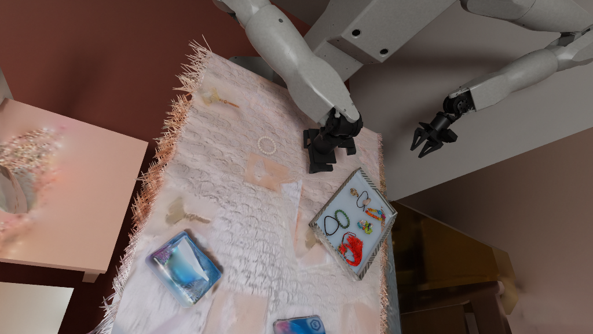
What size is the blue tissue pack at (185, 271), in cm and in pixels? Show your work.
Real size ≈ 13.4 cm
Opposite edges: (162, 244), (205, 293)
Size in the image = √((205 − 162)² + (293 − 244)²) = 65 px
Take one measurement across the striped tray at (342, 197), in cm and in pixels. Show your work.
Real size ≈ 24.0 cm
Opposite edges: (332, 195), (378, 251)
Size in the image = √((378 − 332)² + (251 − 195)²) = 72 px
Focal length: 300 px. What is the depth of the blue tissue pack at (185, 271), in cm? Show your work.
Depth = focal length × real size ÷ size in the image = 300 × 13.4 ÷ 65 = 61.8 cm
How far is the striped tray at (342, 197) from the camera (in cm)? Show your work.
Depth = focal length × real size ÷ size in the image = 300 × 24.0 ÷ 72 = 100.0 cm
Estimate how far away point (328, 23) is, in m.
1.014
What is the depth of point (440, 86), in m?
1.869
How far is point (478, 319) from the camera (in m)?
1.087
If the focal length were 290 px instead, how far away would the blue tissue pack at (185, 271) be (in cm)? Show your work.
Depth = focal length × real size ÷ size in the image = 290 × 13.4 ÷ 65 = 59.8 cm
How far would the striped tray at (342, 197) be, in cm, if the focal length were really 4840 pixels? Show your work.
Depth = focal length × real size ÷ size in the image = 4840 × 24.0 ÷ 72 = 1613.3 cm
